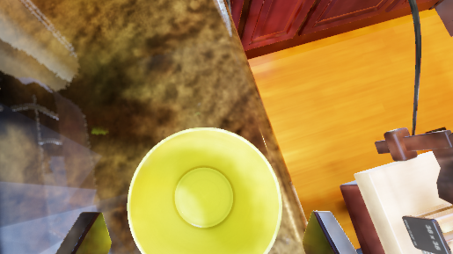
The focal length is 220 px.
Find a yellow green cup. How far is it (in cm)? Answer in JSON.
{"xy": [210, 176], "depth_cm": 19.5}
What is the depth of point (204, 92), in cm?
21.3
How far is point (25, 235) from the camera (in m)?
0.187
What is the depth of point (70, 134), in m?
0.204
